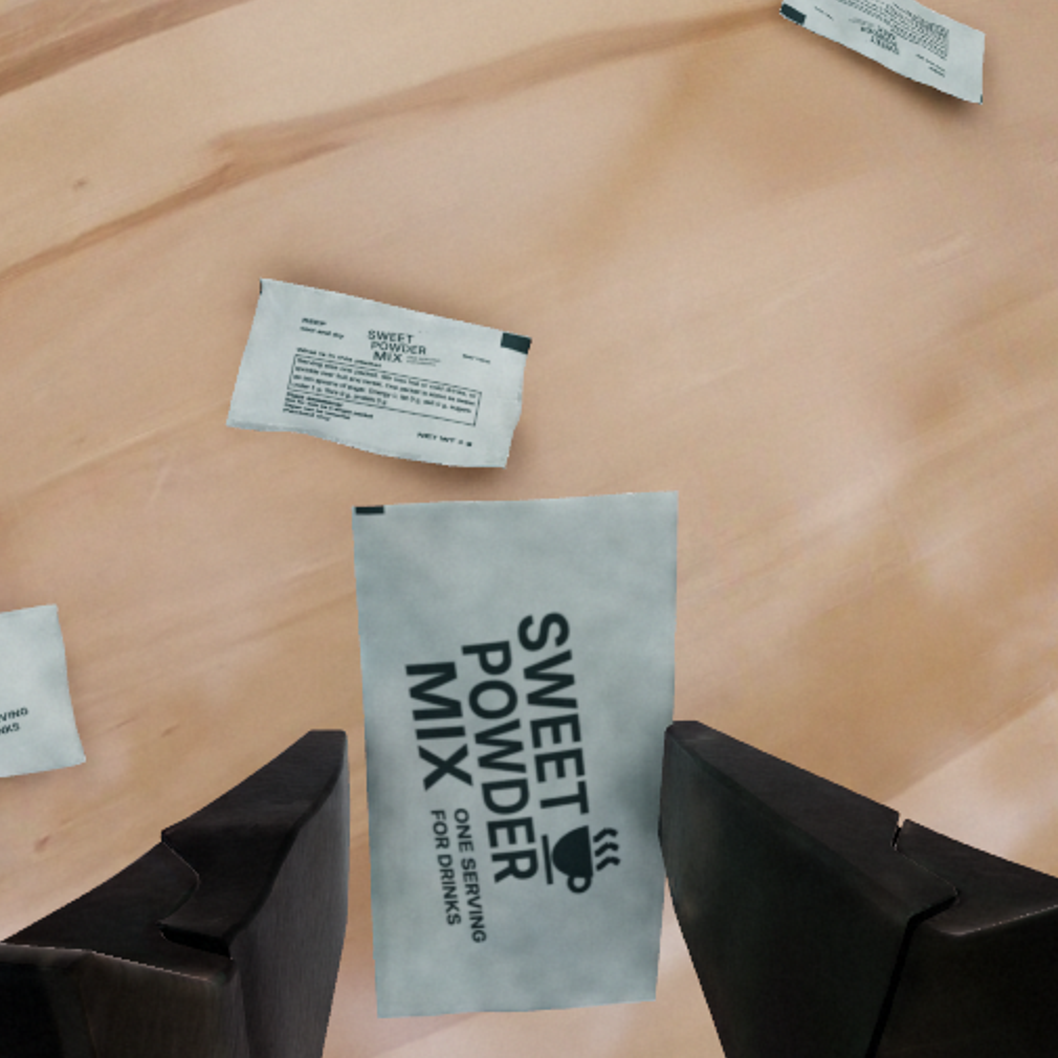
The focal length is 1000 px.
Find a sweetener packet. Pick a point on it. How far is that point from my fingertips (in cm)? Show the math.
Where the fingertips would meet: pixel (516, 773), depth ≈ 10.7 cm
Sweetener packet: pixel (520, 830), depth ≈ 10.4 cm
Ahead = object depth - fingertip depth = 10.4 - 10.7 = -0.3 cm
Right of the fingertips ≈ 0.0 cm
Down from the fingertips ≈ 0.6 cm
Total distance = √(ahead² + right² + down²) = √((-0.3)² + 0.0² + 0.6²) = 0.7 cm
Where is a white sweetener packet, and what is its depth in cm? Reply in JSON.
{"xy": [929, 38], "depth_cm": 22.6}
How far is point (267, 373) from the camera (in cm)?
20.7
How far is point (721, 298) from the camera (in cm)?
21.7
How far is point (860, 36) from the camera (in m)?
0.23
